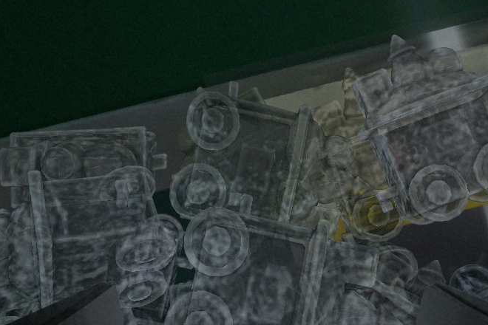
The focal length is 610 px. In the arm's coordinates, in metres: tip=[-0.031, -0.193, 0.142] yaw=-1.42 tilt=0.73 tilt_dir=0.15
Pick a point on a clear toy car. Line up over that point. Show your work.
Clear toy car: pixel (467, 130)
Where the gripper would land: (263, 242)
Error right in the picture ~ 0.077 m
Error up in the picture ~ 0.039 m
Picture right, in the arm's axes = (cos(yaw), sin(yaw)) = (cos(-1.42), sin(-1.42)) = (0.150, -0.989)
Picture up, in the arm's axes = (-sin(yaw), cos(yaw)) = (0.989, 0.150)
Move = error right * picture right + error up * picture up = 0.077 * (0.150, -0.989) + 0.039 * (0.989, 0.150) = (0.050, -0.070) m
Goal = tip + move = (-0.031, -0.193) + (0.050, -0.070) = (0.019, -0.263) m
Distance to move = sqrt(0.050**2 + (-0.070)**2) = 0.086 m
Lined up to begin with (within 0.02 m)? 0.086 >= 0.02, so no
